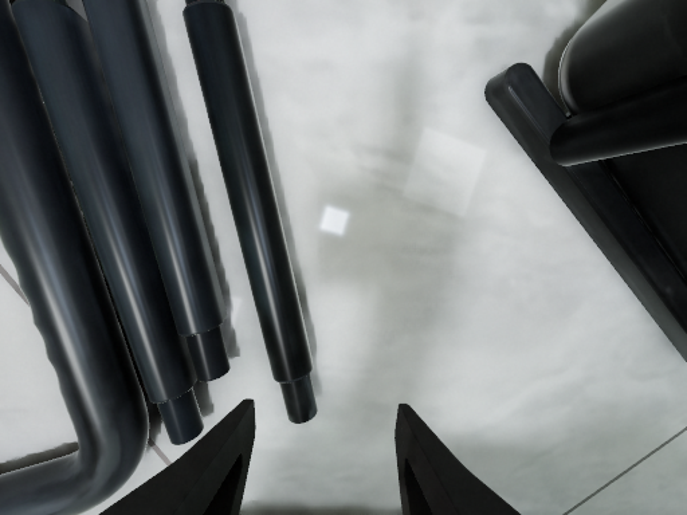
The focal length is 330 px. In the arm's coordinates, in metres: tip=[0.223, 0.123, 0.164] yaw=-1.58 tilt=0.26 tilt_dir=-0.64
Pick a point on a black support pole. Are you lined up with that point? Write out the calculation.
Black support pole: pixel (260, 236)
Where the gripper would land: (303, 299)
Offset right in the image ≈ -0.028 m
Offset up in the image ≈ 0.048 m
Image right, in the arm's axes = (cos(yaw), sin(yaw)) = (cos(-1.58), sin(-1.58)) = (-0.009, -1.000)
Image up, in the arm's axes = (-sin(yaw), cos(yaw)) = (1.000, -0.009)
Move = offset right × image right + offset up × image up = -0.028 × (-0.009, -1.000) + 0.048 × (1.000, -0.009) = (0.048, 0.028) m
Goal = tip + move = (0.223, 0.123) + (0.048, 0.028) = (0.271, 0.151) m
Length of the move = √(0.048² + 0.028²) = 0.056 m
Lined up (within 0.02 m)? 0.056 ≥ 0.02, so no
